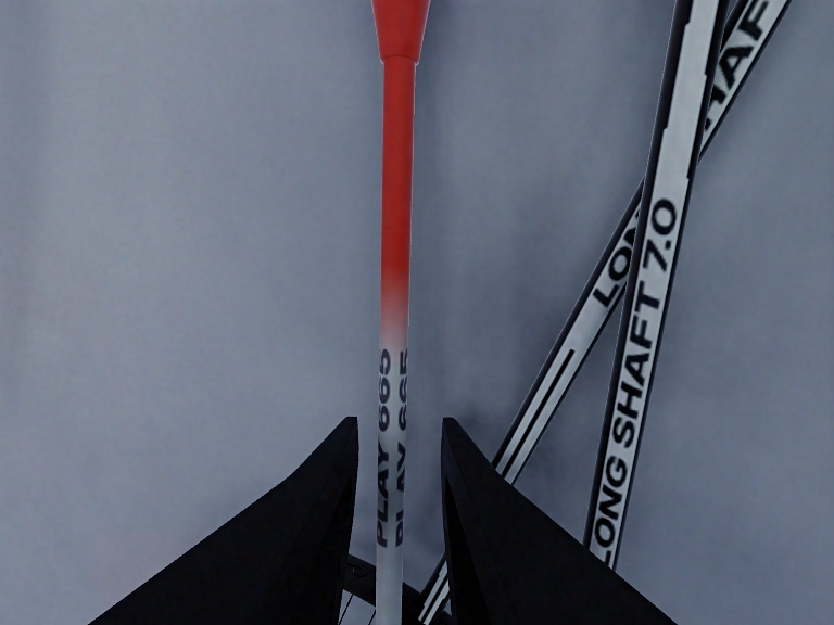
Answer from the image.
Compute the distance from the fingertips to pixel <19, 524>. Reply in plain English. roughly 26.0 cm
Compute the distance from the fingertips to pixel <264, 423>. Reply in plain English. roughly 6.7 cm
Compute the distance from the fingertips to pixel <480, 327>. Reply in plain English. roughly 3.7 cm
